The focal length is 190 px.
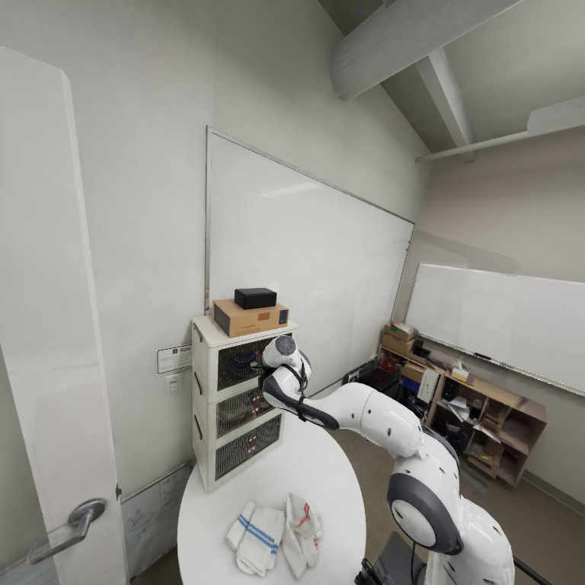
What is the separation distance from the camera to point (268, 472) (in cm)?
106.5

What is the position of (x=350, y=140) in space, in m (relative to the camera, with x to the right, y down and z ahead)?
(0.423, -1.102, 1.393)

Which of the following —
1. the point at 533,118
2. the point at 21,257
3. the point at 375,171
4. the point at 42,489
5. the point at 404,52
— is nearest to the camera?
the point at 21,257

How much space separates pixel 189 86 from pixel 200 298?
88.8 centimetres

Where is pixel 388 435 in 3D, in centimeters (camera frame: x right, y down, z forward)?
(20.7, 30.7, 41.3)

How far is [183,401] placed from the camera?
1085 millimetres

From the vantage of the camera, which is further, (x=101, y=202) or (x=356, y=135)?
(x=356, y=135)

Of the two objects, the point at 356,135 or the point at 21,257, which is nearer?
the point at 21,257

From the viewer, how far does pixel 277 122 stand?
1.027m

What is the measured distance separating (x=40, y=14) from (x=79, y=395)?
108.9cm

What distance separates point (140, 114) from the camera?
70.4 centimetres

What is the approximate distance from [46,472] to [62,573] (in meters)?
0.456

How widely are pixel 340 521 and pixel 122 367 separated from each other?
1.240m

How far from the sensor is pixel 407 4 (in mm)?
819

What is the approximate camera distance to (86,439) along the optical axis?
61.0 centimetres

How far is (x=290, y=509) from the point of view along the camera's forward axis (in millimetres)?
873

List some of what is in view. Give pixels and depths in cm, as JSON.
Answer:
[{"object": "black case", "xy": [259, 296], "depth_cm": 92.0}, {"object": "white towel", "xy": [254, 551], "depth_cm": 76.4}, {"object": "cardboard box", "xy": [276, 317], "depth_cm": 94.9}]

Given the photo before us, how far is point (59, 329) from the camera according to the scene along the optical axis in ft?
1.693
